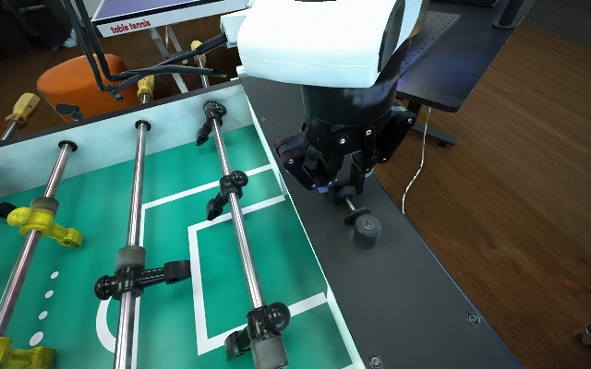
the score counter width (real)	1.0 inches.
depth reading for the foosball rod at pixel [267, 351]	9.3 inches.
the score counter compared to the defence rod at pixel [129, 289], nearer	The score counter.
